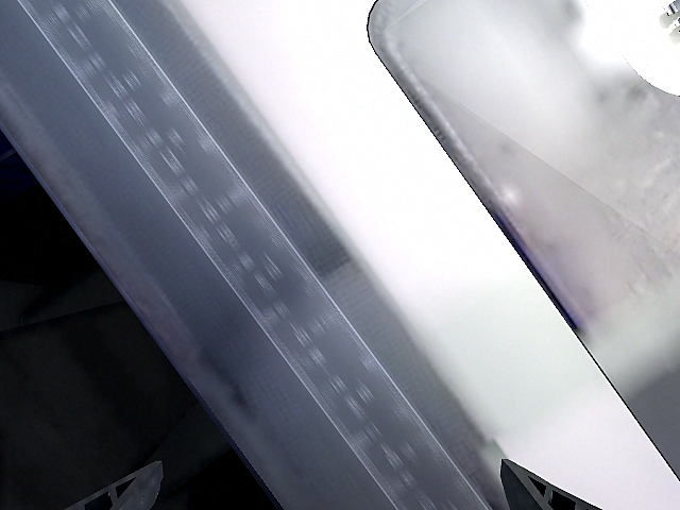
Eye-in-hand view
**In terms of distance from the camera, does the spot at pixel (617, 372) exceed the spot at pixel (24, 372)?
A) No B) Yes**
A

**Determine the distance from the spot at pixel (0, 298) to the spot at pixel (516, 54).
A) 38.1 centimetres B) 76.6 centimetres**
B

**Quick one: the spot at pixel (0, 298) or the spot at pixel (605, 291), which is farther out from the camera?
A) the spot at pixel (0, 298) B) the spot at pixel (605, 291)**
A

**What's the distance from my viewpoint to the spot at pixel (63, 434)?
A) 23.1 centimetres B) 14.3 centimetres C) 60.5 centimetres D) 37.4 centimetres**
D

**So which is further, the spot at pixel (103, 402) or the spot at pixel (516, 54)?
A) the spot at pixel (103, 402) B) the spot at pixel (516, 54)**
A

